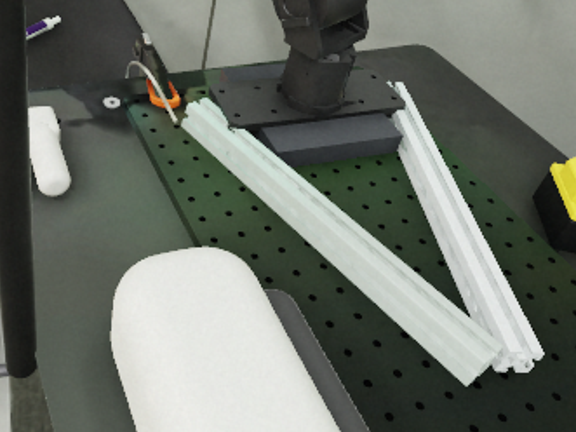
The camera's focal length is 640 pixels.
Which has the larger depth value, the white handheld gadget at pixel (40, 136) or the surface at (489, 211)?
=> the surface at (489, 211)
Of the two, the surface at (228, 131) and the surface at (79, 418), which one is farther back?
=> the surface at (228, 131)
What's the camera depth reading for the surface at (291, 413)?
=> ~353 millimeters
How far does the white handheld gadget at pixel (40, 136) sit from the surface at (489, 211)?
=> ~419 millimeters
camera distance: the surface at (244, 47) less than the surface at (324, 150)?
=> no
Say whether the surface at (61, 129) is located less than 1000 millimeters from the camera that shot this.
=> yes
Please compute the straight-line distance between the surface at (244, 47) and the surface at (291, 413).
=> ~1113 millimeters
